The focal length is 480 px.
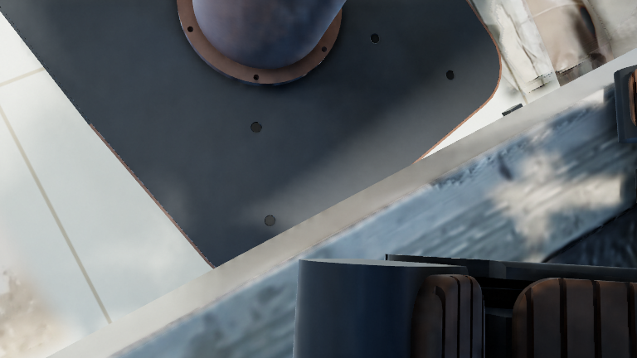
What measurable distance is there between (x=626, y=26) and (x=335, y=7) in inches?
29.02

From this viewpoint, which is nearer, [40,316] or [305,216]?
[305,216]

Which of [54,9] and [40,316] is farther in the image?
[40,316]

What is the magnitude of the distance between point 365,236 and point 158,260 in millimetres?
733

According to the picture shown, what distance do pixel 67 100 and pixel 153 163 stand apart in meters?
0.343

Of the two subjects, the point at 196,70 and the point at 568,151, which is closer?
the point at 568,151

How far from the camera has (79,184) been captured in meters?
0.769

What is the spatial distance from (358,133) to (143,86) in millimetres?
253

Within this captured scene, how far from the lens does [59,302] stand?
0.751 m

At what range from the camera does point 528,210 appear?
12.9cm

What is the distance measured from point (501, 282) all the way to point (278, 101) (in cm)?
51.3

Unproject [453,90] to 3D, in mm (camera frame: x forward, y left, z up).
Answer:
(621, -173, 113)

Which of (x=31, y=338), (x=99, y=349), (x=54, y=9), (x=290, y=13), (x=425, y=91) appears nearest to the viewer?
(x=99, y=349)

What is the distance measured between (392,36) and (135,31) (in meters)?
0.304

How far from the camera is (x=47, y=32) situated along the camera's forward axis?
0.516 metres

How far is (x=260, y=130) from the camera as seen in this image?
56.2 centimetres

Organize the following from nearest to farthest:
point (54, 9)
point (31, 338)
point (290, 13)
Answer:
point (290, 13) < point (54, 9) < point (31, 338)

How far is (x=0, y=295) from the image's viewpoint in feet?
2.406

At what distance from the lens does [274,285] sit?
0.112 metres

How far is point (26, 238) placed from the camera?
747mm

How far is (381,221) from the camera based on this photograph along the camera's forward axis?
11.9cm

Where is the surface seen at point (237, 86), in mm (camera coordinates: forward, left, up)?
(559, 93, 107)

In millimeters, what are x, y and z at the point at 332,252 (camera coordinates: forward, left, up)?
(116, -3, -18)
